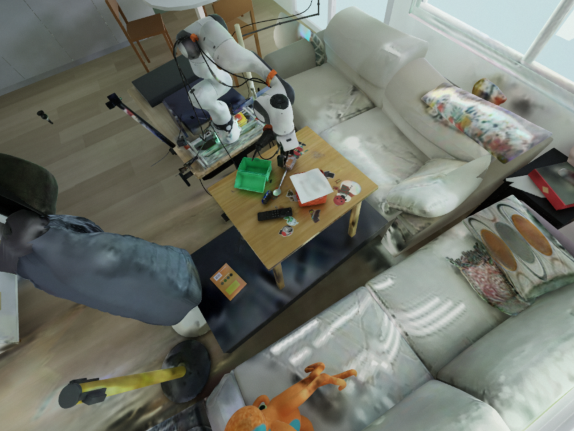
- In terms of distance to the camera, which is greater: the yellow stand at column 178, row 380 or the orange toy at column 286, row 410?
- the yellow stand
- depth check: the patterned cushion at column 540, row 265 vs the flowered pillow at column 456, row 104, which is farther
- the flowered pillow
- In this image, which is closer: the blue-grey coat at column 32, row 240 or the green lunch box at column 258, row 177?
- the blue-grey coat
